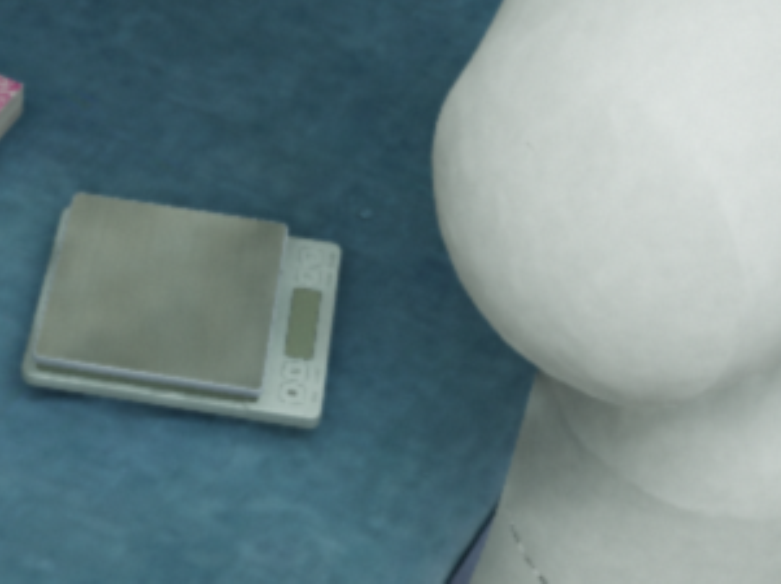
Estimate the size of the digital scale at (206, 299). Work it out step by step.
Real span ≈ 12.6 cm
Opposite edges: (41, 285), (331, 331)
Apparent span = √((331 - 41)² + (331 - 285)²) = 294 px
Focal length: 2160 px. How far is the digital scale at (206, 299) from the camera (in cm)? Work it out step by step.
Distance = focal length × real span / apparent span = 2160 × 12.6 / 294 = 92.6 cm
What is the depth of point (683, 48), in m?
0.473
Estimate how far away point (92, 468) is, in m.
0.877
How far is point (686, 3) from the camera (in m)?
0.475
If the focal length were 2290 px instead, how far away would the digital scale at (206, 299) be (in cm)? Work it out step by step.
Distance = focal length × real span / apparent span = 2290 × 12.6 / 294 = 98.1 cm
